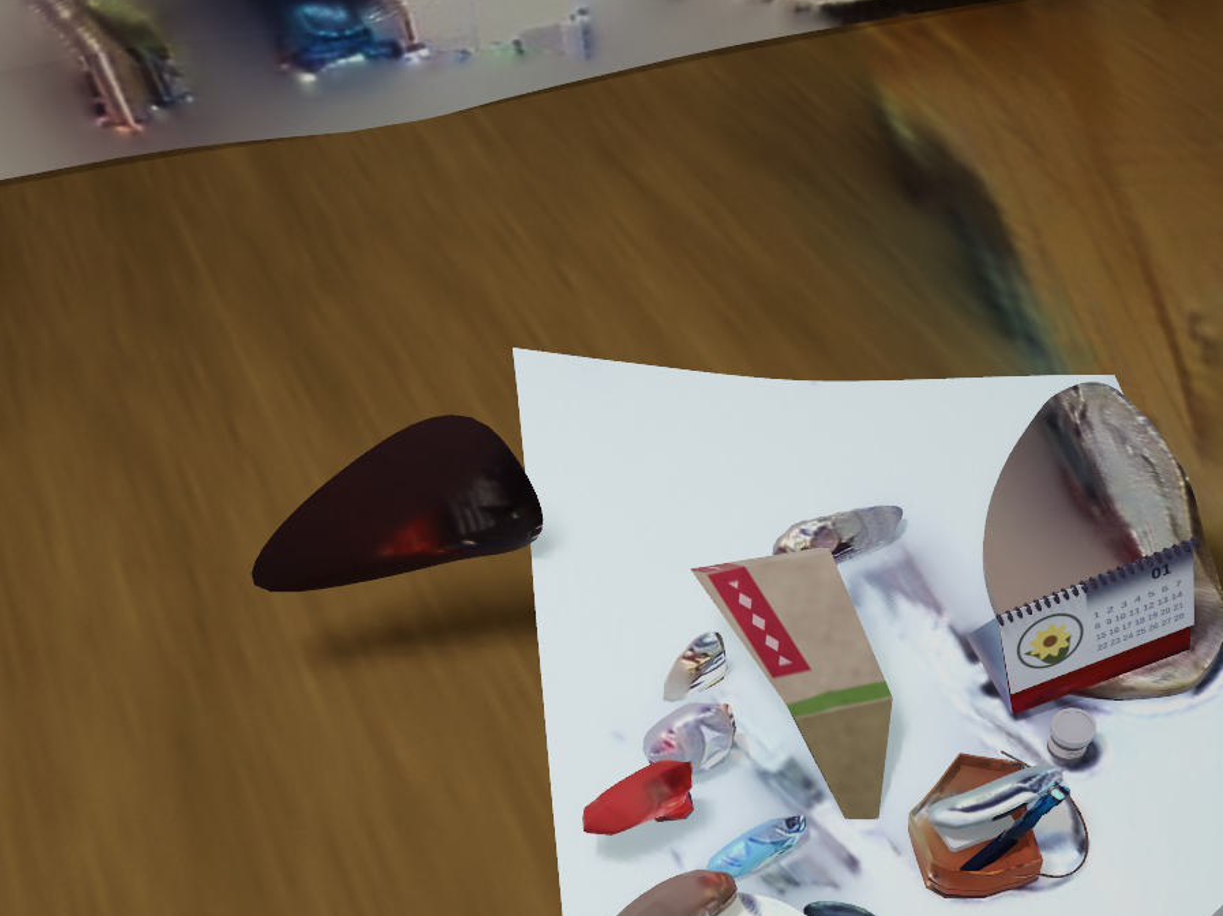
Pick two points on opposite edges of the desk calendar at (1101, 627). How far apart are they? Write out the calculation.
Actual size: about 26.1 cm
Endpoints: (988, 673), (1194, 591)
Apparent size = sqrt((1194 - 988)^2 + (673 - 591)^2) = 222 px
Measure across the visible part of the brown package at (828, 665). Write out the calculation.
Actual size: about 12.6 cm
Endpoints: (780, 696), (868, 641)
Apparent size = sqrt((868 - 780)^2 + (696 - 641)^2) = 104 px
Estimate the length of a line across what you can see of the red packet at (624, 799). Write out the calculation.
Actual size: about 13.2 cm
Endpoints: (583, 809), (692, 785)
Apparent size = sqrt((692 - 583)^2 + (809 - 785)^2) = 112 px
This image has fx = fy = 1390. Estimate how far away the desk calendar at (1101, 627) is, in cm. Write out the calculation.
Distance from the camera = focal length * actual size / apparent size = 1390 * 26.1 / 222 = 163.4 cm
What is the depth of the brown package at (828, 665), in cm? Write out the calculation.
Distance from the camera = focal length * actual size / apparent size = 1390 * 12.6 / 104 = 168.4 cm
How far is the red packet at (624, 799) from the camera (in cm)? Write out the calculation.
Distance from the camera = focal length * actual size / apparent size = 1390 * 13.2 / 112 = 163.8 cm
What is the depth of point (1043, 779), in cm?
157.5
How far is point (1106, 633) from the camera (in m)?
1.687
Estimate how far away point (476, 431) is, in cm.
176.7
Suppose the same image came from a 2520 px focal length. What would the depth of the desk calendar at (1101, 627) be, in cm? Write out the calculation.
Distance from the camera = focal length * actual size / apparent size = 2520 * 26.1 / 222 = 296.3 cm
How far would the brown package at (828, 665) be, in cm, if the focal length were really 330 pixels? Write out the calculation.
Distance from the camera = focal length * actual size / apparent size = 330 * 12.6 / 104 = 40.0 cm
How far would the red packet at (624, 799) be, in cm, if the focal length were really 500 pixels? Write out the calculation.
Distance from the camera = focal length * actual size / apparent size = 500 * 13.2 / 112 = 58.9 cm
